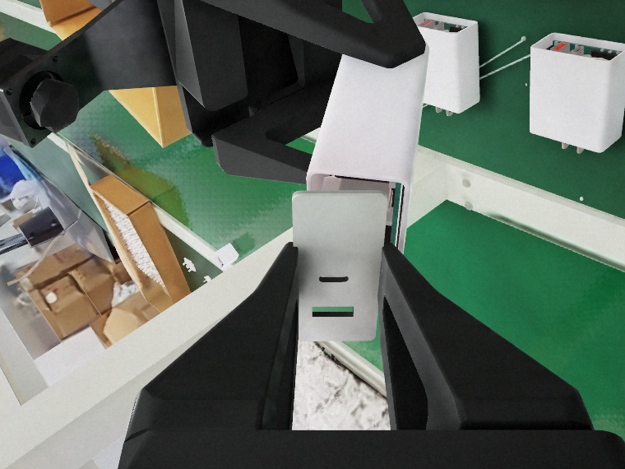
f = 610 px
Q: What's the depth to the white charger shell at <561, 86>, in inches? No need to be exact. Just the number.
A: 15
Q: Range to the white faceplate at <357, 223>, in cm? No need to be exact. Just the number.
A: 15
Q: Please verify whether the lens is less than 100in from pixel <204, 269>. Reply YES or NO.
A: YES
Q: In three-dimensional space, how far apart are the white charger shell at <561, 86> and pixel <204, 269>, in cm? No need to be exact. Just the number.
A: 110
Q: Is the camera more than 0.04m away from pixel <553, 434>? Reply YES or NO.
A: YES
